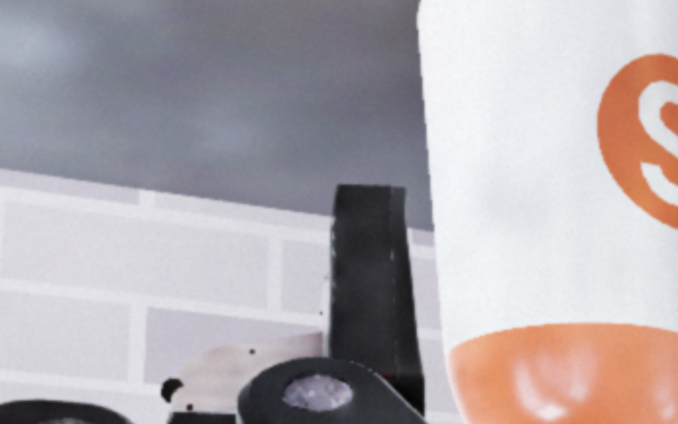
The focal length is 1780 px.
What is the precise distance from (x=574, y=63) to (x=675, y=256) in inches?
0.94

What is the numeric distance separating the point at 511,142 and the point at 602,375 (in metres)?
0.028

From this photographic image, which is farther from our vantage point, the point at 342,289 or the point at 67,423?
the point at 342,289

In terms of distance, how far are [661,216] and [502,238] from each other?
0.018 meters

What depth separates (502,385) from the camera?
0.190 m

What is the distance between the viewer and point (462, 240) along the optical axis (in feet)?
0.645

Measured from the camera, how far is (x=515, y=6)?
0.198 metres

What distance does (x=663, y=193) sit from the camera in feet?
0.633

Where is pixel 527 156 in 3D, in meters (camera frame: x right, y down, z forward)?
(0.020, -0.006, 0.193)

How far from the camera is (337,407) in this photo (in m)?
0.121

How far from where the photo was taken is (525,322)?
0.619 ft

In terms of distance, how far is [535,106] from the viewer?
194 millimetres

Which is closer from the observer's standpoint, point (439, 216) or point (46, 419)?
point (46, 419)

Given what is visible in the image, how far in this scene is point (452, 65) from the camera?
7.98 inches

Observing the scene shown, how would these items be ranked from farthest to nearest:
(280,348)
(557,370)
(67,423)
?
(557,370), (280,348), (67,423)

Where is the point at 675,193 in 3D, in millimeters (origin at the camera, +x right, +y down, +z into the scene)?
(37, -2, 194)

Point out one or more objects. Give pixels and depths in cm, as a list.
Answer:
- white shaker [549, 130]: 19.3 cm
